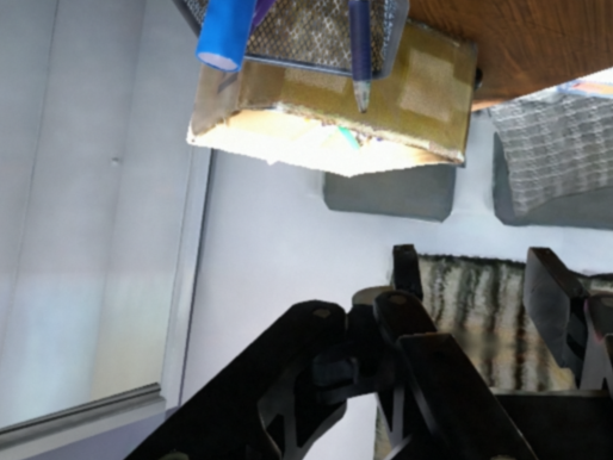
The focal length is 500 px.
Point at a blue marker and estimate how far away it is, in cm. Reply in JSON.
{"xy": [229, 24], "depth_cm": 20.2}
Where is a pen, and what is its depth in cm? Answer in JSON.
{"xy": [359, 67], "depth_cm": 25.2}
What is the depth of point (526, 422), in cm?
8.5
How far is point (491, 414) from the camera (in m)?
0.077
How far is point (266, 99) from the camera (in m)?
0.350
